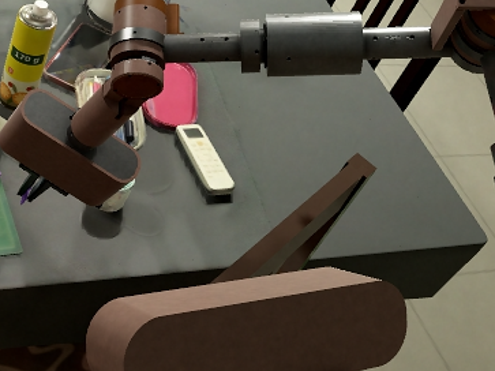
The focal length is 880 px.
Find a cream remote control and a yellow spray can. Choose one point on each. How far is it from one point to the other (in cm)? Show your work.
Cream remote control: at (195, 149), depth ≈ 139.3 cm
Yellow spray can: at (34, 51), depth ≈ 127.8 cm
Gap across the image ≈ 28.1 cm
Depth gap = 139.3 - 127.8 = 11.5 cm
Straight-line distance = sqrt(gap across the image^2 + depth gap^2) = sqrt(28.1^2 + 11.5^2) = 30.4 cm
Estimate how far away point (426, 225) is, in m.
1.459
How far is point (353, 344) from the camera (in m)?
0.421
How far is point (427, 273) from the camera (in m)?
1.499
